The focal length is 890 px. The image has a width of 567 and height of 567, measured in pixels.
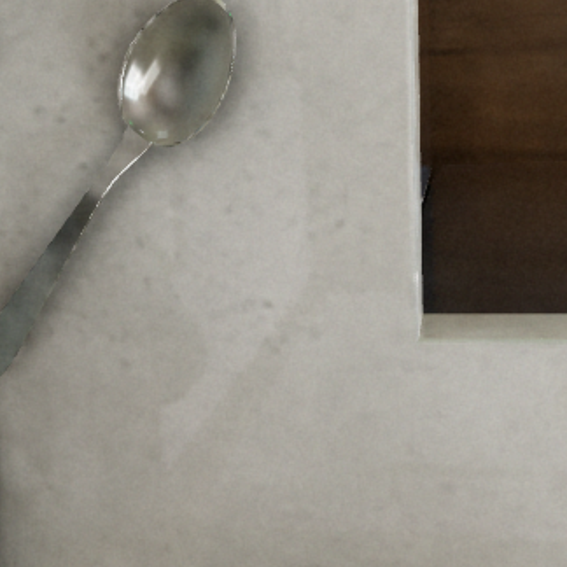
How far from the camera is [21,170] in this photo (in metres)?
0.315

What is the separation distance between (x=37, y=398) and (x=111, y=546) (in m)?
0.065

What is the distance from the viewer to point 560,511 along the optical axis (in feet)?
1.003

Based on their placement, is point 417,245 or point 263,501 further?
point 263,501

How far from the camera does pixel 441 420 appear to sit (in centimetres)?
30.6

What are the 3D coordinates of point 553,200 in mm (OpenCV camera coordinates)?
(219, -67, 718)

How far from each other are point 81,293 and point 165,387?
4.6 cm

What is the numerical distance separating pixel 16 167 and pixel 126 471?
11.9 cm

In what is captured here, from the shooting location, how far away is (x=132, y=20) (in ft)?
0.971

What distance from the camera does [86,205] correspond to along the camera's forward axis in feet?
0.984

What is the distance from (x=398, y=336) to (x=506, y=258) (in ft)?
0.736

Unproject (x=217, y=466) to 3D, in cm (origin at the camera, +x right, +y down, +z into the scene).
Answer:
(-2.4, 6.7, 32.7)

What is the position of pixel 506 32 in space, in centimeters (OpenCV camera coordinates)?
(28.4, -32.0, 113.1)

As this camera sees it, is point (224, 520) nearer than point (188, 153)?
No

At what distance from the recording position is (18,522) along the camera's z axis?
1.143ft

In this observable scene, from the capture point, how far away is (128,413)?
1.078 ft

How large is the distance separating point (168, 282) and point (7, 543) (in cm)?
13.0

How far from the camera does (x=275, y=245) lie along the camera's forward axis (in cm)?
30.4

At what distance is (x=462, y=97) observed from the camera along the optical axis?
115.8 cm

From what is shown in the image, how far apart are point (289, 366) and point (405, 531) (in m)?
0.073
